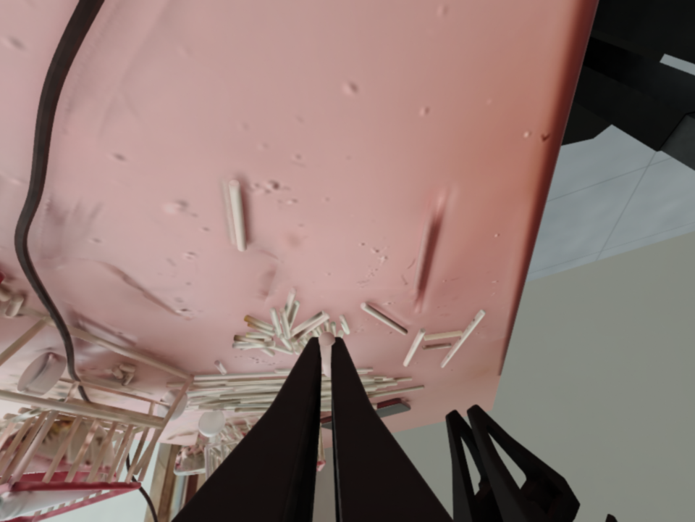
Query: Work out how far the dark cord near [38, 177] is from the surface at [199, 467]. In meters, please. Answer in JSON.
Result: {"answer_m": 0.456}
Query: The surface at [690, 61] or the dark cord near [38, 177], farther from camera? Answer in JSON.
Result: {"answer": "surface at [690, 61]"}
Query: Tell me the distance from the viewpoint to the surface at [199, 467]. In meters, please. Answer in JSON.
Result: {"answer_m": 0.406}
Query: Please report the distance between the lens and the surface at [43, 386]. In meters, please. Answer in JSON.
Result: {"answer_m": 0.195}
Query: What's the range from the camera to the surface at [74, 13]? In meters, please. Answer in JSON.
Result: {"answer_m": 0.076}
